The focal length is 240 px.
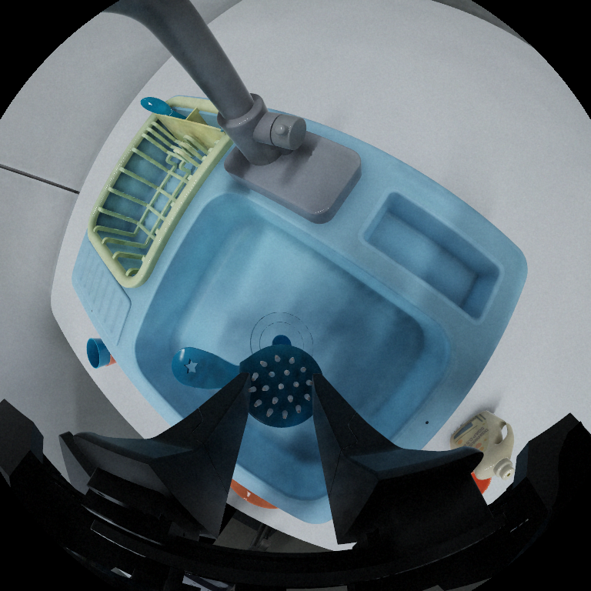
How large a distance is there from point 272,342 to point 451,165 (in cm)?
27.5

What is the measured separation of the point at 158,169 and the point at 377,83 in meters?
0.32

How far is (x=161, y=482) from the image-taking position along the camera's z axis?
0.03 meters

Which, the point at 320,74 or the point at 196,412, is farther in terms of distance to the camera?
the point at 320,74

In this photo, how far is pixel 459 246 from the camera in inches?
5.01

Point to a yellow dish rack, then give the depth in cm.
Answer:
(199,128), 16.1 cm

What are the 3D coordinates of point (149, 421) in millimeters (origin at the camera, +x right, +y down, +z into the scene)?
(-228, 197, 286)

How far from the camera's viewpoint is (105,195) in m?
0.18

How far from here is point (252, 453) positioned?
6.44 inches

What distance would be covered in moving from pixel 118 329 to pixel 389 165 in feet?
0.83

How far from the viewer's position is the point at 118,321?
17.2 centimetres

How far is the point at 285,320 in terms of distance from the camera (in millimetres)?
202

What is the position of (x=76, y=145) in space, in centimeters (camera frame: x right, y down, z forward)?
(-50.3, -34.4, 29.5)

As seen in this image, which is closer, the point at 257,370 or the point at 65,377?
the point at 257,370

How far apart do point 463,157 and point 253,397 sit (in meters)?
0.32

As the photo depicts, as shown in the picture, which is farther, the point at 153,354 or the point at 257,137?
the point at 153,354

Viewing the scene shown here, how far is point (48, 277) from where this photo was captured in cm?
37.2

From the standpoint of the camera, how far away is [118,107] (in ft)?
1.08
